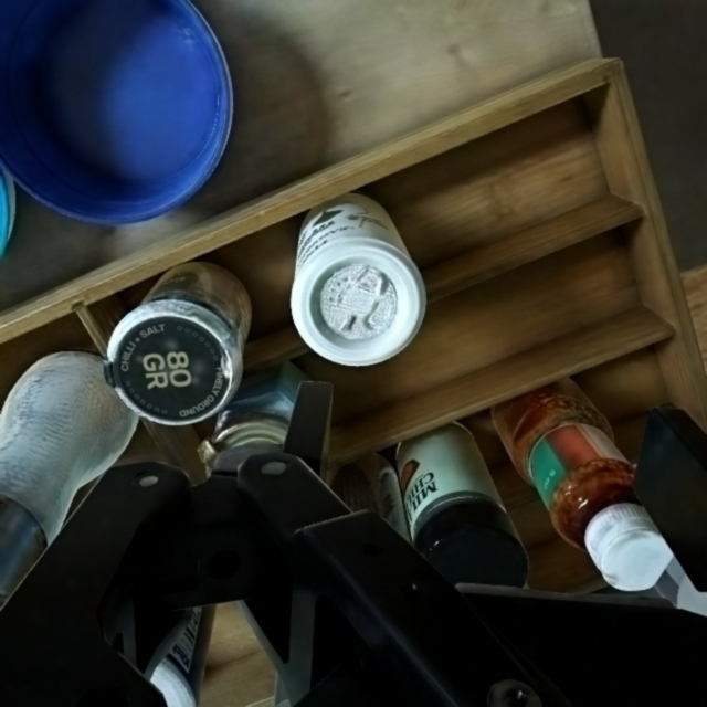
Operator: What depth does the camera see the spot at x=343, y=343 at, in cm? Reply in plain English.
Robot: Around 27.6 cm.
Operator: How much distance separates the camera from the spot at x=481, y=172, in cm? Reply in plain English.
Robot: The spot at x=481, y=172 sits about 36.4 cm away.
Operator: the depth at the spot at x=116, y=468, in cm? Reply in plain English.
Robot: Approximately 11.5 cm.
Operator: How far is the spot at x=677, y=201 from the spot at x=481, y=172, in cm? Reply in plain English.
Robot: Around 39.7 cm, point to point.
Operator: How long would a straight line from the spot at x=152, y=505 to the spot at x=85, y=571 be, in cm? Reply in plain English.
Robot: That's roughly 1.6 cm.
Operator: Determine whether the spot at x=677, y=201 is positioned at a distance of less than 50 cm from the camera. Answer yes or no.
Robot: no
